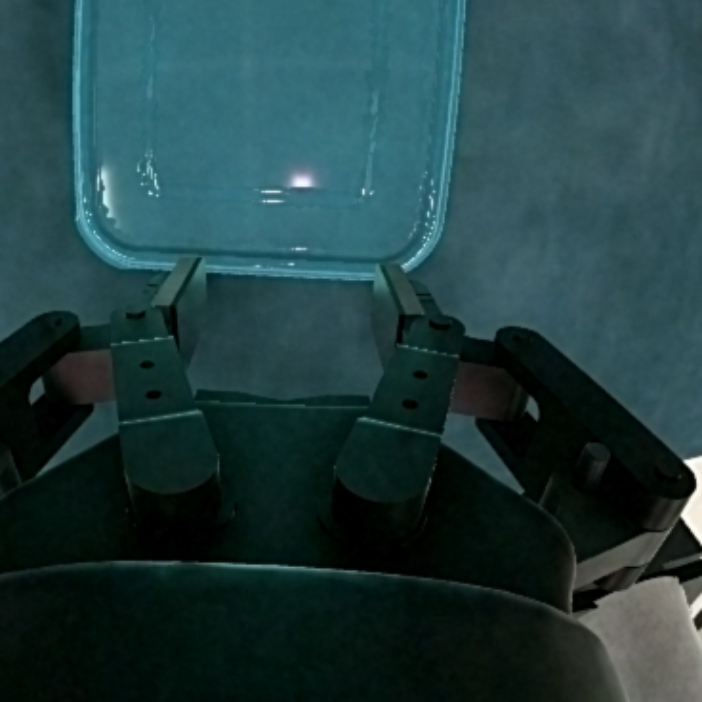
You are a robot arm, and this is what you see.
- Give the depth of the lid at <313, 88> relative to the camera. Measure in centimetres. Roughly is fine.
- 13 cm
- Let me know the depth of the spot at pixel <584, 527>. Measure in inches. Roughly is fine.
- 3 in
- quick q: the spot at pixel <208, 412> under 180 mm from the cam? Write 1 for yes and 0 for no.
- 1
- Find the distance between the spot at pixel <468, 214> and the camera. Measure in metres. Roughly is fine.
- 0.16 m
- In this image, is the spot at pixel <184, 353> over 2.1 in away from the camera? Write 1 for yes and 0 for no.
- 1
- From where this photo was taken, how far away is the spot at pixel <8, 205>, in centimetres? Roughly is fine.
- 14 cm
